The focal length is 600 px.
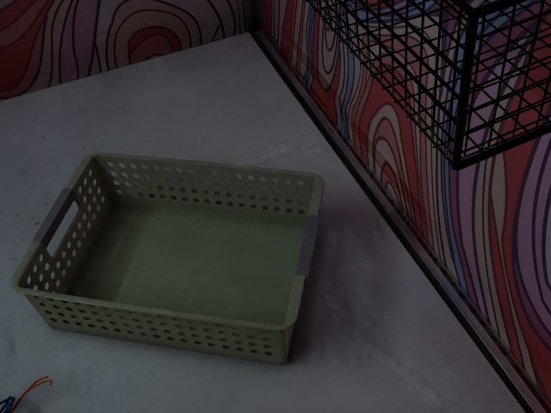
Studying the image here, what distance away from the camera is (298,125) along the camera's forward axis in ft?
2.863

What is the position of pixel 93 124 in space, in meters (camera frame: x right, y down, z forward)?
(-0.276, -0.125, 0.903)

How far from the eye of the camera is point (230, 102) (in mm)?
919

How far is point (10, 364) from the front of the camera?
0.633 m

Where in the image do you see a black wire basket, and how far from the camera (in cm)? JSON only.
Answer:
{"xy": [469, 29], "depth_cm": 22.2}

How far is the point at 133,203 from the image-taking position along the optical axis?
2.540 feet

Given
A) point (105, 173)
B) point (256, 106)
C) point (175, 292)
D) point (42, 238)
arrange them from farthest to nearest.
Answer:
point (256, 106) → point (105, 173) → point (175, 292) → point (42, 238)

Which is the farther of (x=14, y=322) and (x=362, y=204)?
(x=362, y=204)

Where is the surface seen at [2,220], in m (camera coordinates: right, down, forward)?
(-0.358, 0.019, 0.777)

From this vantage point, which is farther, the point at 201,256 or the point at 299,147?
the point at 299,147

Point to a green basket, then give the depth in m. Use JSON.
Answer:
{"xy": [166, 246], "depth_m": 0.728}

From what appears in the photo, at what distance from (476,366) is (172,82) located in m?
0.629

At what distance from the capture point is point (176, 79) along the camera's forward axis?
0.969 meters

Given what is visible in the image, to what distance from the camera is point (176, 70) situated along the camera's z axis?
0.987m

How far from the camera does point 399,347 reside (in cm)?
62.2

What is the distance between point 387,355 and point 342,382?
0.056 m

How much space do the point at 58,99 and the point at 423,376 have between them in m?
0.695

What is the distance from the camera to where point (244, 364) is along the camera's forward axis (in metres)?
0.618

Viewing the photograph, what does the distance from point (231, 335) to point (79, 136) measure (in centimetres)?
45.5
